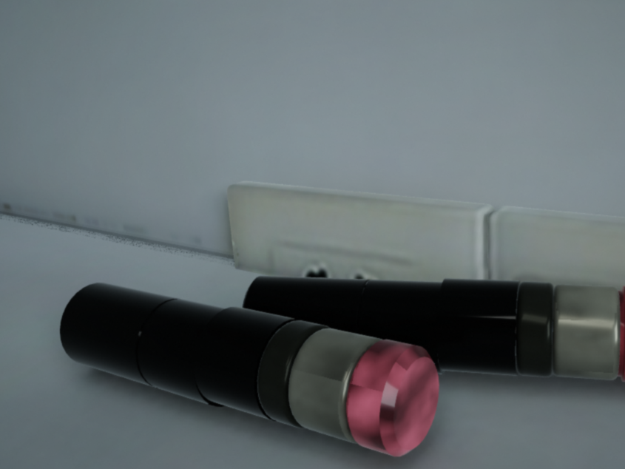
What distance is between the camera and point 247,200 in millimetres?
218

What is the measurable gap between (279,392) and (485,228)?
0.073 m

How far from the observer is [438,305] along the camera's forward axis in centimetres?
13.9

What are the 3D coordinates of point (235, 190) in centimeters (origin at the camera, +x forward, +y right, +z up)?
(22.0, -2.3, 1.3)

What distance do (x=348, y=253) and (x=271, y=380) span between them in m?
0.079

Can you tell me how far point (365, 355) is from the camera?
0.381ft

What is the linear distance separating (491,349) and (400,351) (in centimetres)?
2.9

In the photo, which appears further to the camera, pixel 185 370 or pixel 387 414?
pixel 185 370

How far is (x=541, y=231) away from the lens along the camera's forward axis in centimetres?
16.0

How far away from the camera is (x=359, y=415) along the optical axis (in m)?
0.113

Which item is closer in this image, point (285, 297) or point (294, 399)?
point (294, 399)

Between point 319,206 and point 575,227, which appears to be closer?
point 575,227

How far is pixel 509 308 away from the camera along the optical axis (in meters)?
0.135

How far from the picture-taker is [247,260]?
225 millimetres

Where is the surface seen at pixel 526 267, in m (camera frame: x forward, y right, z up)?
(0.164, 0.048, -0.007)

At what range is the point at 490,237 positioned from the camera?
169 millimetres
